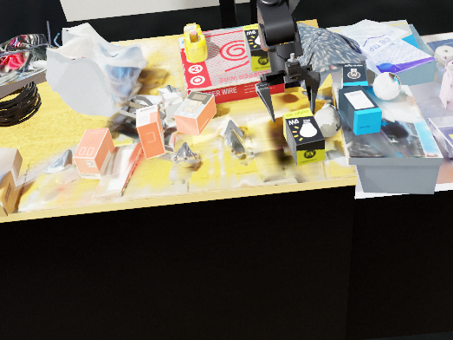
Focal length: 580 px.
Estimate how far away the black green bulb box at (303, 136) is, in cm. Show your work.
Physical size ≈ 11.6 cm
Edge pixels: (298, 110), (310, 163)
Size in pixels = √((310 - 298)² + (163 - 110)²) = 54 px
Distance from the camera = focal length × physical size / size in pixels = 580 × 11.6 / 54 = 124.6 cm
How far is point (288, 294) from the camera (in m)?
1.45
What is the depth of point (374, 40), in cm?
141.2
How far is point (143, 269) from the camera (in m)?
1.34
